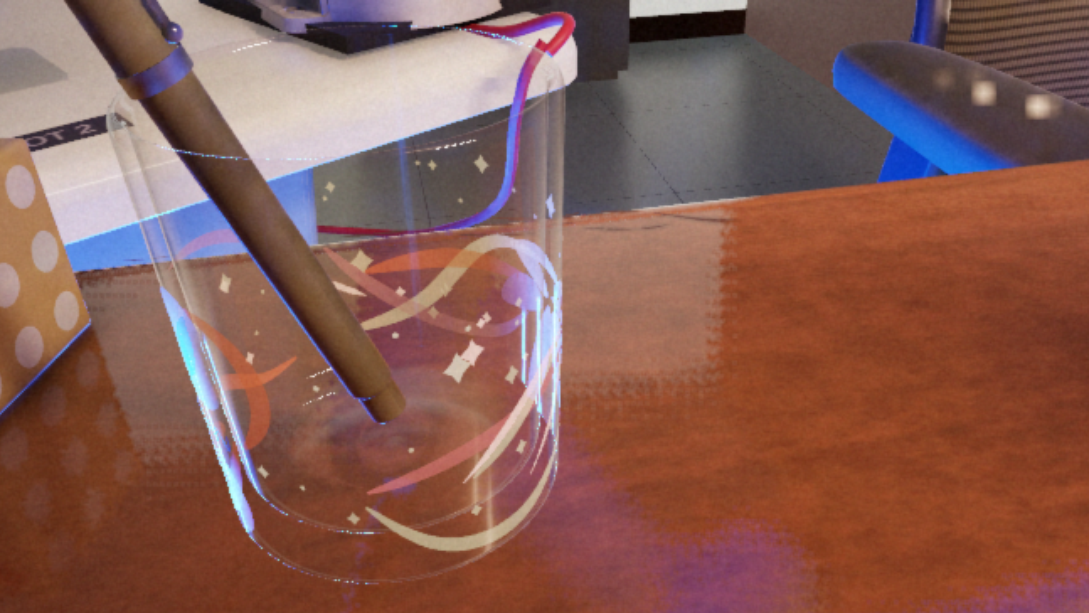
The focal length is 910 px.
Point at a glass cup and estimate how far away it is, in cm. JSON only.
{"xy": [382, 435], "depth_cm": 15.8}
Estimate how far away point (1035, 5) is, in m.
0.842
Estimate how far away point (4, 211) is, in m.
0.230
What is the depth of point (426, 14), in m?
0.576
